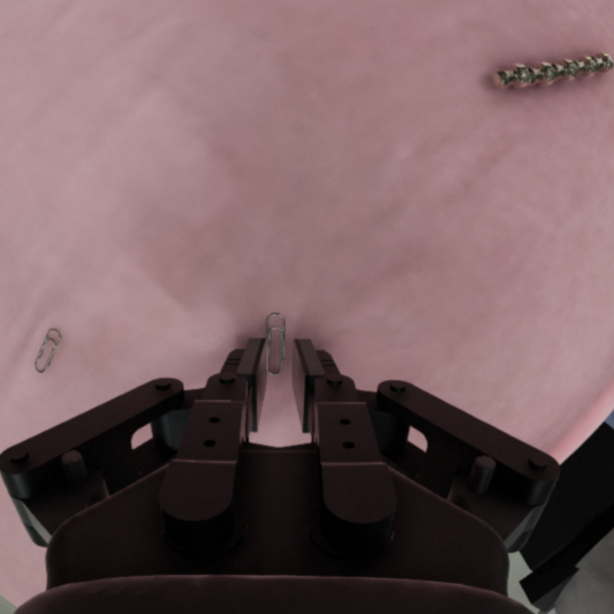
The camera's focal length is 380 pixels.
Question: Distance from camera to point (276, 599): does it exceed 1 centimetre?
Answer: Yes

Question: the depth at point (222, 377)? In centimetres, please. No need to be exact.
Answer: Depth: 11 centimetres.

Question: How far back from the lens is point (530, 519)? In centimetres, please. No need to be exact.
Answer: 7 centimetres or so.

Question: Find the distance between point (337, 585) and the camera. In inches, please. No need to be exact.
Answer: Estimated at 1 inch.

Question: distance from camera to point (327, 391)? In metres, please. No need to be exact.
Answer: It's 0.11 metres away.

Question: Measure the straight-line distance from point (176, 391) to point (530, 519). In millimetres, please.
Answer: About 98 millimetres.

